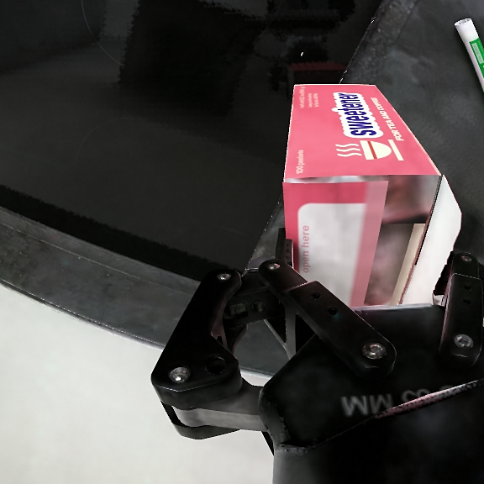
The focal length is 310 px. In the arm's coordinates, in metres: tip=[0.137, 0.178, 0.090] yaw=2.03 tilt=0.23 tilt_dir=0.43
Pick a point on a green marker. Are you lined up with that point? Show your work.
Green marker: at (479, 59)
Spot straight below the gripper: (329, 147)
Gap right in the image ≈ 0.153 m
Gap up in the image ≈ 0.091 m
Image right, in the arm's axes = (cos(yaw), sin(yaw)) = (cos(2.03), sin(2.03)) = (-0.443, 0.896)
Image up, in the arm's axes = (-sin(yaw), cos(yaw)) = (-0.896, -0.443)
Move = gap right × image right + gap up × image up = 0.153 × (-0.443, 0.896) + 0.091 × (-0.896, -0.443) = (-0.149, 0.097) m
Goal = tip + move = (0.137, 0.178) + (-0.149, 0.097) = (-0.012, 0.275) m
Length of the move = √((-0.149)² + 0.097²) = 0.178 m
Lined up (within 0.02 m)? 0.178 ≥ 0.02, so no
